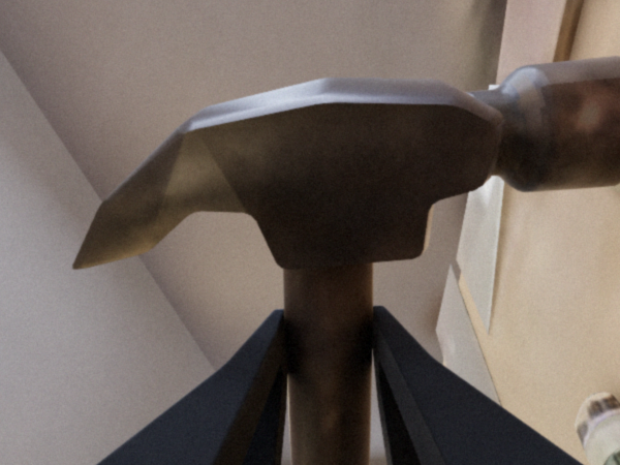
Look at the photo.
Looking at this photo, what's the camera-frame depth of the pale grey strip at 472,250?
around 33.3 inches

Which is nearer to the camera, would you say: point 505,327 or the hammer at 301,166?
the hammer at 301,166

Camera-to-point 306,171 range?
around 3.1 inches

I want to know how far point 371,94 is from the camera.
around 2.8 inches

